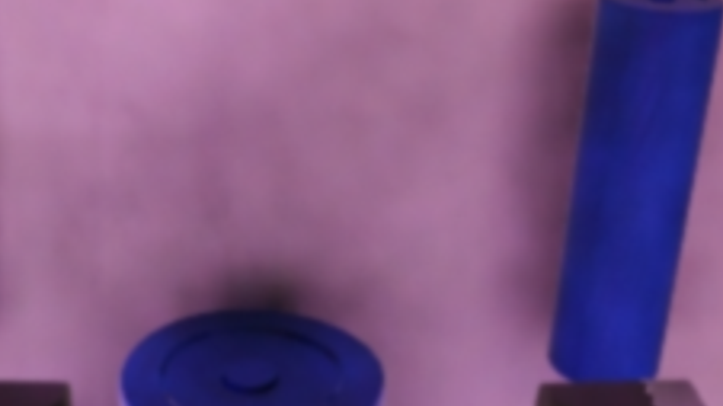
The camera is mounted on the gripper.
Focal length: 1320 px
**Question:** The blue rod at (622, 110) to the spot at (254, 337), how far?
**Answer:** 53 mm.

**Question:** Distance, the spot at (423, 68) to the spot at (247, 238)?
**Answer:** 31 mm.

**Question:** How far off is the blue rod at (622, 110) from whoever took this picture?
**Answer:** 152 mm.

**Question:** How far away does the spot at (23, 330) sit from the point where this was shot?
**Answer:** 172 mm.

